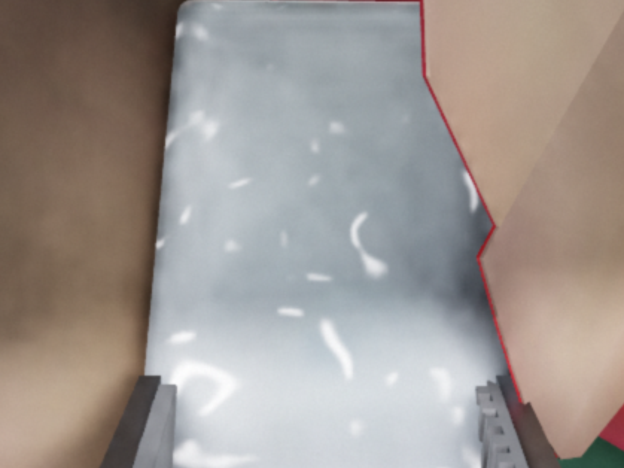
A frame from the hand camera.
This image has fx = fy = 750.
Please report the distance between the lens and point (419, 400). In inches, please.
approximately 4.7 inches

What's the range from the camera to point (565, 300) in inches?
approximately 4.7 inches

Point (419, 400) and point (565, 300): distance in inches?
approximately 1.1 inches

